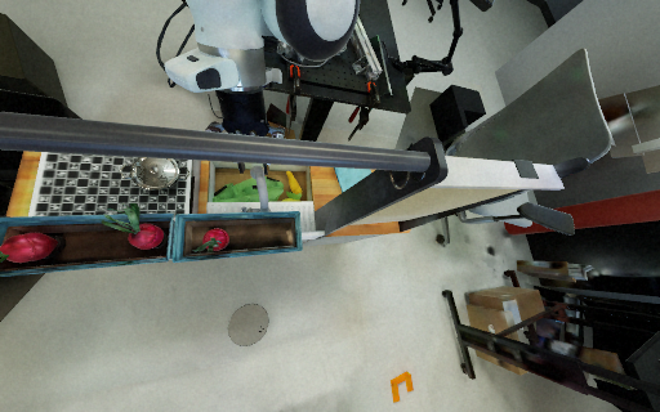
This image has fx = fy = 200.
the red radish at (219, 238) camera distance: 43.4 cm
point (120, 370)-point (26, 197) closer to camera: point (26, 197)
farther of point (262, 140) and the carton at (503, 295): the carton at (503, 295)
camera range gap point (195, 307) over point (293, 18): 76.1 cm
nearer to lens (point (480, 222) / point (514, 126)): point (514, 126)
